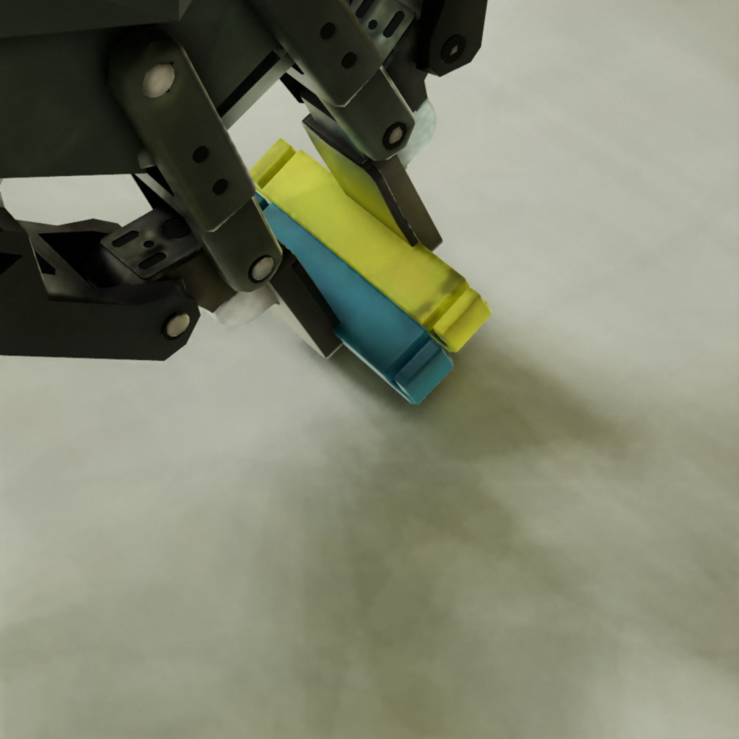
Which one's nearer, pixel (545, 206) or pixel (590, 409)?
pixel (590, 409)
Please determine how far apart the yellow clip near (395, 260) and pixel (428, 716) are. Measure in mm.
98 millimetres
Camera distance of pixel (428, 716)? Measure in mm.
267 millimetres
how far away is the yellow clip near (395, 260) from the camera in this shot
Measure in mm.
321 millimetres
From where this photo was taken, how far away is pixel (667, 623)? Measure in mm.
287 millimetres
